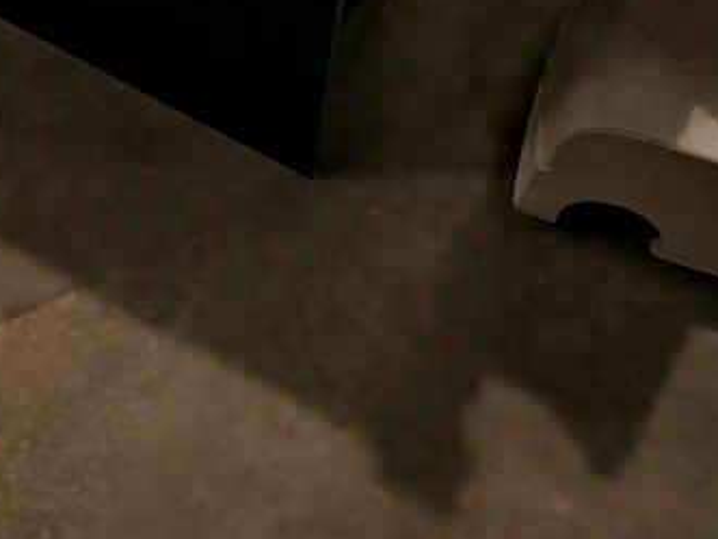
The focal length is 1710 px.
How far back from the lens is the point at (14,321)?
=> Around 204 centimetres
Estimate the camera's range to the point at (267,494).
=> Around 199 centimetres
Distance of the point at (267,494) relative to the point at (347,349)?
=> Around 20 centimetres
Does the point at (264,416) sit beyond the 300 centimetres mark from the camera?
=> Nope
How far into the scene is the point at (126,102), counting from the camera?
=> Around 217 centimetres
depth of the point at (554,182)
=> Around 204 centimetres
